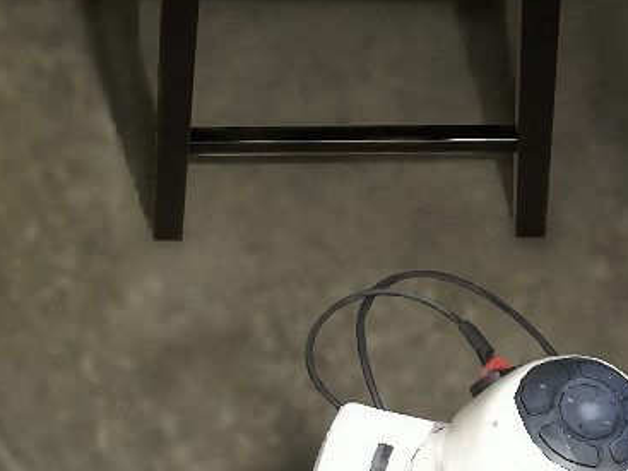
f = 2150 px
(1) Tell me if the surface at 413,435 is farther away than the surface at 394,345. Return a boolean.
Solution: False
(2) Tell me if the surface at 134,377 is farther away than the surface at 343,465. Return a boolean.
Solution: True
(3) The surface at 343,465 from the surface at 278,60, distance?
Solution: 4.4 feet
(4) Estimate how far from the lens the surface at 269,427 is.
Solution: 7.8 feet
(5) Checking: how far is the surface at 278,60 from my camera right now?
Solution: 8.2 feet
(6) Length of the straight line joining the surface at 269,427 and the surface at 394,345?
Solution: 0.5 feet
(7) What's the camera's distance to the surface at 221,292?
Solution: 8.0 feet
